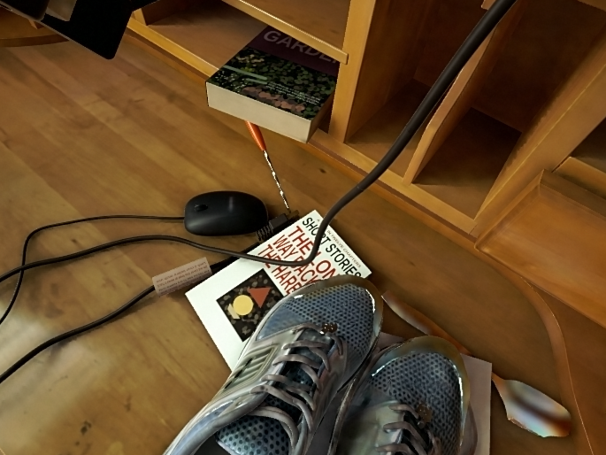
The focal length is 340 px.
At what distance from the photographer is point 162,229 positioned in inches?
17.05

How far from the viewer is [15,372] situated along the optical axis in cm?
34.8

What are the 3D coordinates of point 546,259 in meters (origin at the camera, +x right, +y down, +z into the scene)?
(0.165, 0.021, 0.225)

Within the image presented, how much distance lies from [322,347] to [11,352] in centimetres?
30.3

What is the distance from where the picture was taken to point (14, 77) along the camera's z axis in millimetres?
560

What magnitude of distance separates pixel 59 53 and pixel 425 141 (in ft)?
2.15

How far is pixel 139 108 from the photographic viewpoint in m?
0.54

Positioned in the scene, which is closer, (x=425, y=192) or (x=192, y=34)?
(x=425, y=192)

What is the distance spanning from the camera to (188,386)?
1.139 ft

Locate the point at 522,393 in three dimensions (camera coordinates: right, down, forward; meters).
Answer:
(0.229, 0.171, 0.354)

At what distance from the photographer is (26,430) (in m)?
0.33

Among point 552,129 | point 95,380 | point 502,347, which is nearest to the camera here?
point 552,129

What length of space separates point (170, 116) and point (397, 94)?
0.36m

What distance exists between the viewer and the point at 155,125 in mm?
524

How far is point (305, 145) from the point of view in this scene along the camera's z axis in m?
0.51

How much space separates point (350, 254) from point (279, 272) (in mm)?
86

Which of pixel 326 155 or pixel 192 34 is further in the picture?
pixel 326 155

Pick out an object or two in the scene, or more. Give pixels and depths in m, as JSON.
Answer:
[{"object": "black computer mouse", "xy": [228, 214], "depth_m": 0.419}, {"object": "metal spoon", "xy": [528, 414], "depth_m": 0.341}, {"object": "sneaker", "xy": [410, 451], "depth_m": 0.251}]
